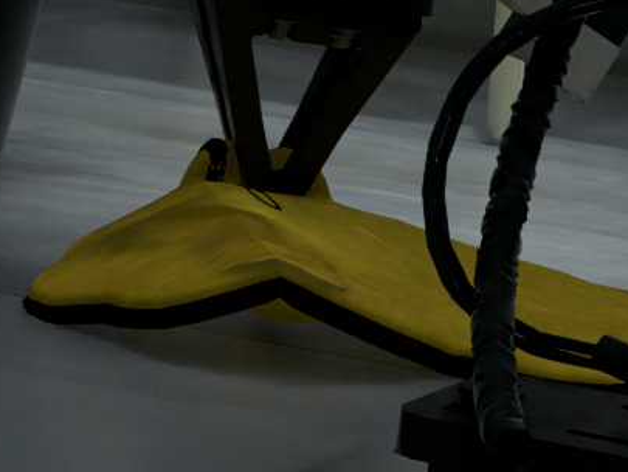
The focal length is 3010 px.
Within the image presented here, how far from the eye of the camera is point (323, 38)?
949mm

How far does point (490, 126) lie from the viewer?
4.998ft

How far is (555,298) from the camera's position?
93.5cm

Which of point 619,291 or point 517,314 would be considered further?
point 619,291

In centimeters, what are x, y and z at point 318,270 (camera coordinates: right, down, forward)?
(0.1, 1.0, 84.9)

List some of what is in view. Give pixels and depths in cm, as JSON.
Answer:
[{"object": "yellow cloth", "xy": [327, 252], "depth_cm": 89.4}]

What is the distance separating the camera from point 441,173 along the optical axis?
2.253ft

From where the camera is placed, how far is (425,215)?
68.4 cm

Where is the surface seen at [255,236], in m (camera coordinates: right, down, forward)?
(-0.017, 0.000, 0.871)

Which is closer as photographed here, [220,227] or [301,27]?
[220,227]

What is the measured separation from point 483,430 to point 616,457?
0.099ft

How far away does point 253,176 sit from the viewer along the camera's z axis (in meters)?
0.969

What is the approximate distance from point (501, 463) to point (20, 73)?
0.616 meters

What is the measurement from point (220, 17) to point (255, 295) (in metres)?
0.138

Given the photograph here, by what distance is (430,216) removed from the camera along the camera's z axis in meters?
0.684

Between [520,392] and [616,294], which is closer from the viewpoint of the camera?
[520,392]

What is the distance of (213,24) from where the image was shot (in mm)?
949
